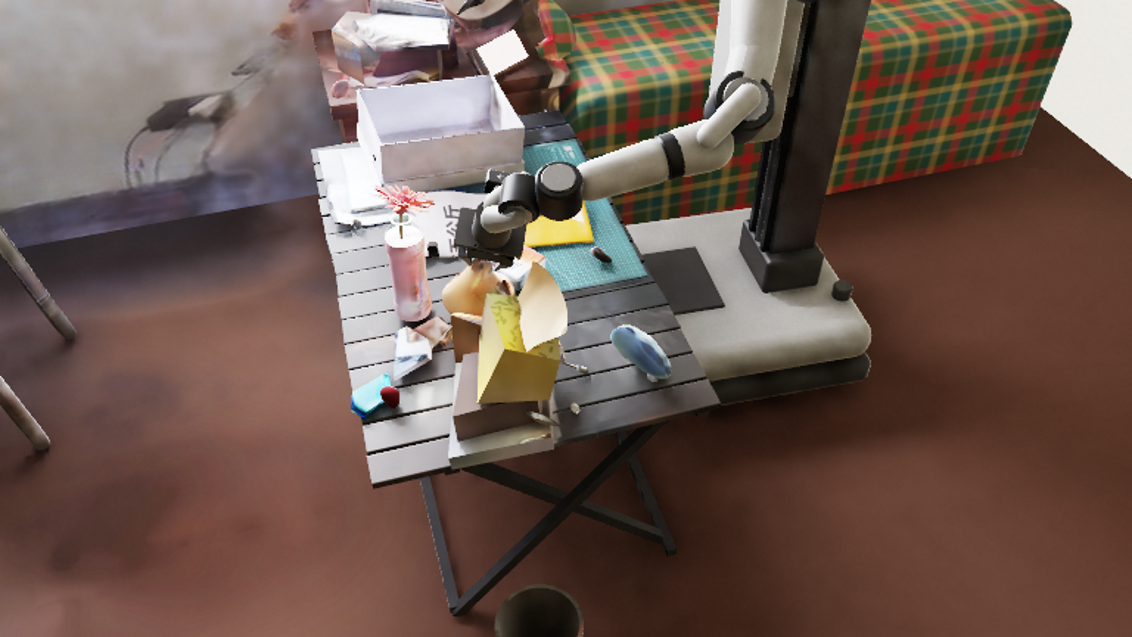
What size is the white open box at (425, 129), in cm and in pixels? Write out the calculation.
Real size ≈ 29.6 cm
Endpoints: (364, 137), (518, 117)
Size in the image = √((518 - 364)² + (137 - 117)²) = 155 px
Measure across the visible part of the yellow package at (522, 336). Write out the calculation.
Real size ≈ 17.0 cm
Endpoints: (520, 400), (525, 281)
Size in the image = √((525 - 520)² + (400 - 281)²) = 119 px
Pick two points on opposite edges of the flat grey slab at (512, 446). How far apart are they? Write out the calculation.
Real size ≈ 14.3 cm
Endpoints: (449, 441), (548, 449)
Size in the image = √((548 - 449)² + (449 - 441)²) = 99 px
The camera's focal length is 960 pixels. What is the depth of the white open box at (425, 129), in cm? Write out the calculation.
Depth = focal length × real size / size in the image = 960 × 29.6 / 155 = 183.3 cm
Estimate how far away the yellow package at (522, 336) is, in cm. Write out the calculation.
Depth = focal length × real size / size in the image = 960 × 17.0 / 119 = 137.1 cm
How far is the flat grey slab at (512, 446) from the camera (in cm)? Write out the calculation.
Depth = focal length × real size / size in the image = 960 × 14.3 / 99 = 138.7 cm
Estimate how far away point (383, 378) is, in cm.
147.9
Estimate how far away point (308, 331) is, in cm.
223.2
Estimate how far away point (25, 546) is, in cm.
181.2
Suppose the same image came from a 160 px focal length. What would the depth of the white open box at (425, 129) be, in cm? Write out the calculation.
Depth = focal length × real size / size in the image = 160 × 29.6 / 155 = 30.6 cm
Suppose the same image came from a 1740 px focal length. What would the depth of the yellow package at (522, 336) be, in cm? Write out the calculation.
Depth = focal length × real size / size in the image = 1740 × 17.0 / 119 = 248.6 cm
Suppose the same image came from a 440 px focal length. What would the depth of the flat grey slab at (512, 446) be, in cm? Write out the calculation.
Depth = focal length × real size / size in the image = 440 × 14.3 / 99 = 63.6 cm
